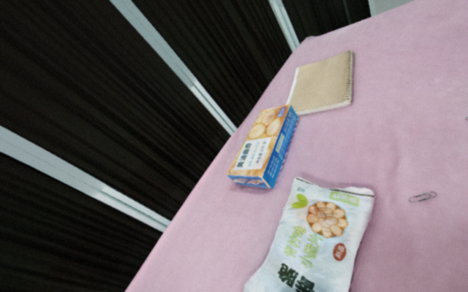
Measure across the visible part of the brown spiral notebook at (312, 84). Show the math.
Actual size ≈ 15.5 cm
Opposite edges: (291, 89), (352, 76)
Apparent size = √((352 - 291)² + (89 - 76)²) = 62 px
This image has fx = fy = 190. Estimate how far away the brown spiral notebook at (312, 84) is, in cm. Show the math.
Depth = focal length × actual size / apparent size = 190 × 15.5 / 62 = 47.5 cm
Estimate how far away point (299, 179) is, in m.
0.320
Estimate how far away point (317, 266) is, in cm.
22.7
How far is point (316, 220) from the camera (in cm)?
25.1
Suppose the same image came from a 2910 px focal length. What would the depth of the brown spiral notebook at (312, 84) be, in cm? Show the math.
Depth = focal length × actual size / apparent size = 2910 × 15.5 / 62 = 727.5 cm
